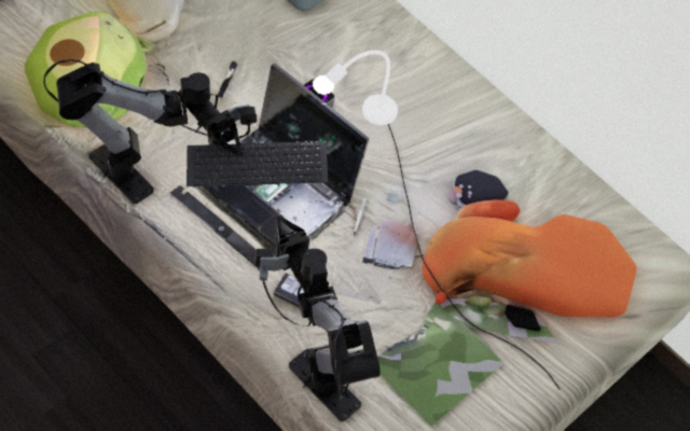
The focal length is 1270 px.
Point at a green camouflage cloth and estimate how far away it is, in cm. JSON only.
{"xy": [447, 377], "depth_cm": 313.9}
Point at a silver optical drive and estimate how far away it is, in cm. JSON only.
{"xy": [397, 246], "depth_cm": 333.0}
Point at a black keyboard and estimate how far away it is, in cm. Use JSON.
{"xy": [224, 172], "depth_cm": 308.0}
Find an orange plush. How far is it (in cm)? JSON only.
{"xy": [593, 275], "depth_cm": 325.5}
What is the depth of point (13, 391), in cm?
350.9
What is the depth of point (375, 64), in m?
3.662
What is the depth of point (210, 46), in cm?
363.0
